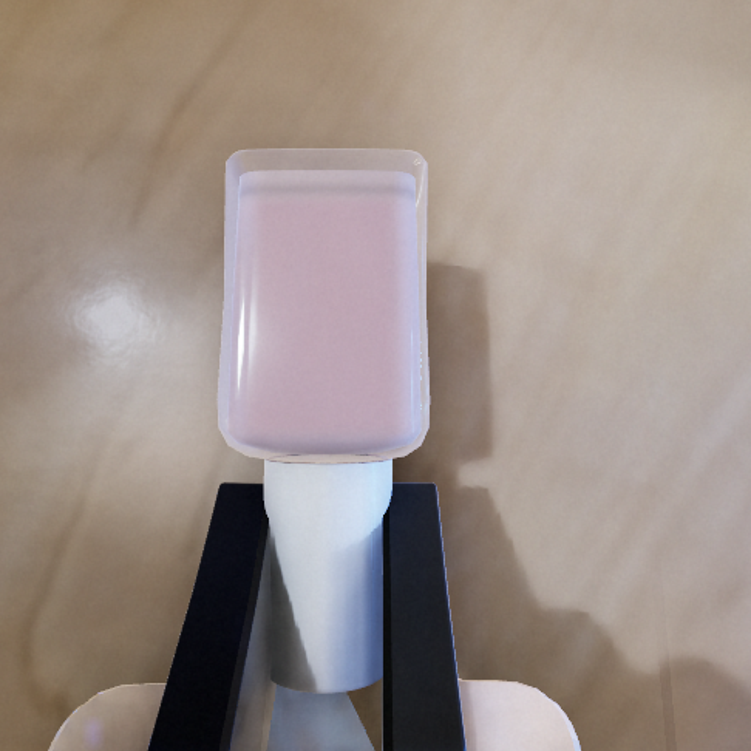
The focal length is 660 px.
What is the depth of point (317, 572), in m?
0.082
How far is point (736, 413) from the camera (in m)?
0.126
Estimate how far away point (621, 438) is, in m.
0.125
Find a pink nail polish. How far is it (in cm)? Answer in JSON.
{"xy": [300, 266], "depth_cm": 8.3}
